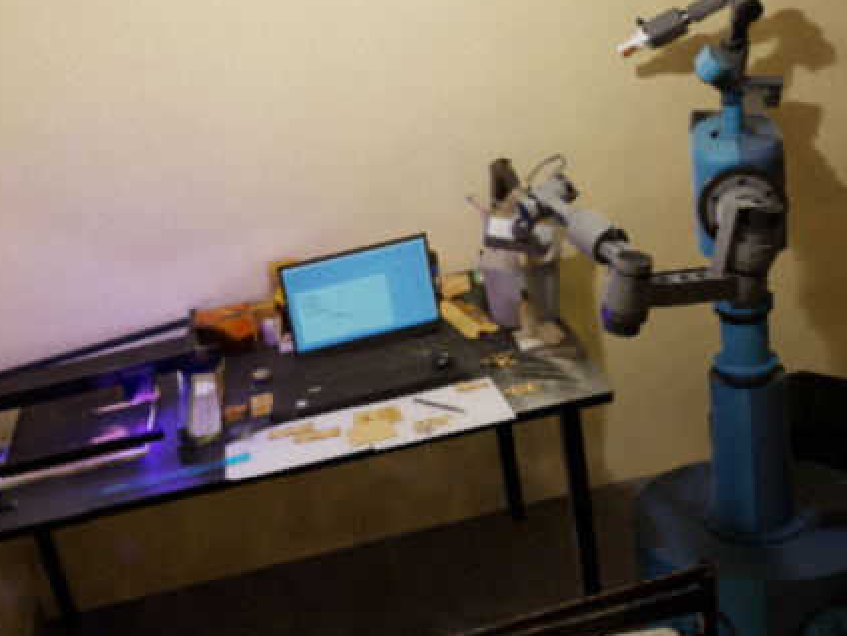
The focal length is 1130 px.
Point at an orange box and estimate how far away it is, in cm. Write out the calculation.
Location: (228, 321)
Edges: (197, 336), (255, 326)
Apparent size = √((255 - 197)² + (336 - 326)²) = 59 px
True size ≈ 14.6 cm
Distance = focal length · true size / apparent size = 1130 · 14.6 / 59 = 279.6 cm
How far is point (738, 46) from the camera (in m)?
2.742
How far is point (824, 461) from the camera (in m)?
2.848
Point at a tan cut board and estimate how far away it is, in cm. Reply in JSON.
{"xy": [457, 314], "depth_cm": 280.7}
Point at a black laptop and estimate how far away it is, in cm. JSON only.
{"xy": [329, 306], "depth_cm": 266.6}
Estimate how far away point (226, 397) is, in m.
2.620
